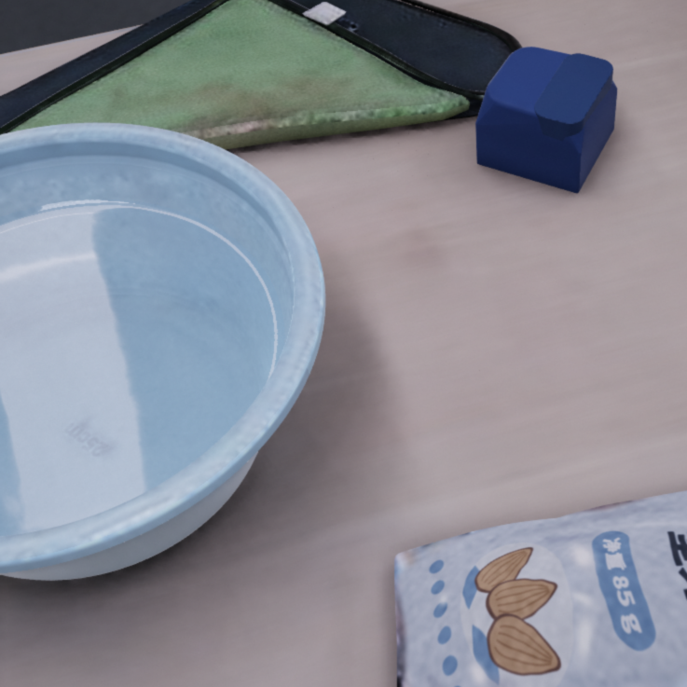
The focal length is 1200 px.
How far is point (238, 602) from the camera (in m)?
0.56
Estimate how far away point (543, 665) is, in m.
0.51
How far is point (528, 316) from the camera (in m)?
0.65
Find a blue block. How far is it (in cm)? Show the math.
Position in the image: (538, 93)
Edges: (529, 178), (566, 53)
Size in pixels = sqrt((566 - 529)^2 + (178 - 53)^2) = 130 px
Physical size: about 7.6 cm
Distance from the camera = focal length * physical size / size in pixels = 1200 * 7.6 / 130 = 70.2 cm
